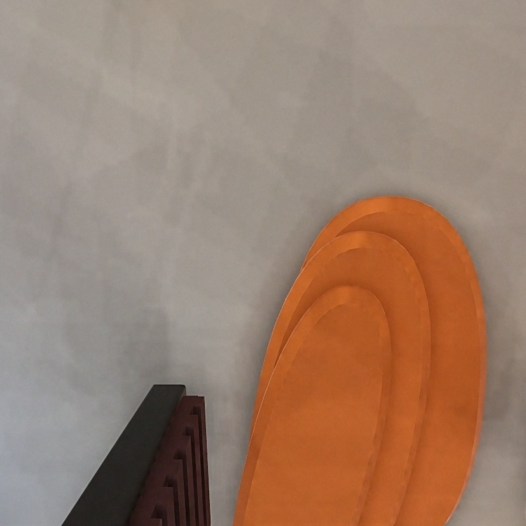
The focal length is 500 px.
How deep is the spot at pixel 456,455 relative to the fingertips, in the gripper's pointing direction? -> 0.9 cm
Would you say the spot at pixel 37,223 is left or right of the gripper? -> left
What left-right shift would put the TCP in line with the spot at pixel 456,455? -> right 1.5 cm
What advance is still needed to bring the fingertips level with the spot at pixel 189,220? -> 1.2 cm
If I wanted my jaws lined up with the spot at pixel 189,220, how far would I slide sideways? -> left 2.7 cm
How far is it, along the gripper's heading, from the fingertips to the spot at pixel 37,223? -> 1.2 cm
